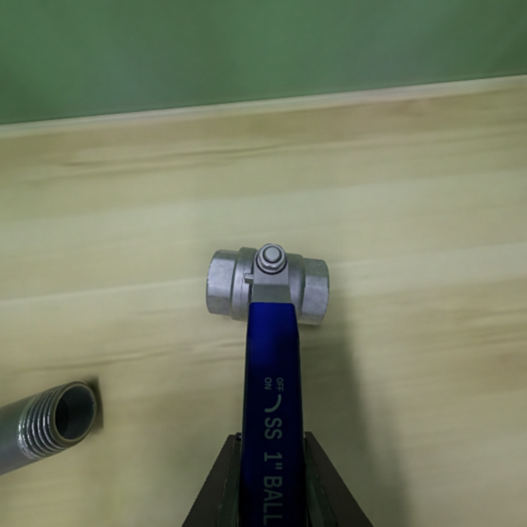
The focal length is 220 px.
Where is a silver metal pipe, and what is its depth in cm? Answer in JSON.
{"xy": [30, 424], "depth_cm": 10.4}
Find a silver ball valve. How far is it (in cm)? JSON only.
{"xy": [250, 278], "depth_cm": 10.3}
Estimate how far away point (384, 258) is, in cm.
15.7
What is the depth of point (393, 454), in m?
0.127
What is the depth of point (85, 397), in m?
0.131
